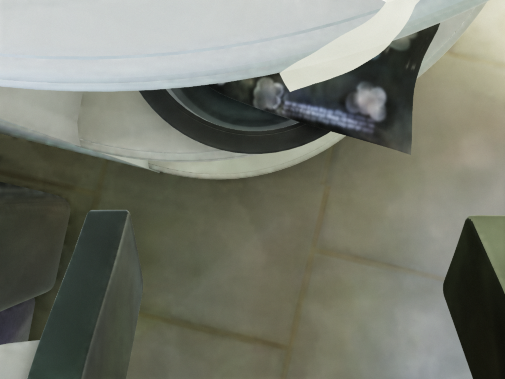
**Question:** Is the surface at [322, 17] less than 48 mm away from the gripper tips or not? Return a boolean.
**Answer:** False

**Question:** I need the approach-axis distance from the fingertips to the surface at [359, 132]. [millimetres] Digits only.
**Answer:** 195

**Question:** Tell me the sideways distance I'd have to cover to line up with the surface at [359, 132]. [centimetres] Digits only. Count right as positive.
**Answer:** +5.6

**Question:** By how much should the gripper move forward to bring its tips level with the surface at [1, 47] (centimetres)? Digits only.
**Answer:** 6.2

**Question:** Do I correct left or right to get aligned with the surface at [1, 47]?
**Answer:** left

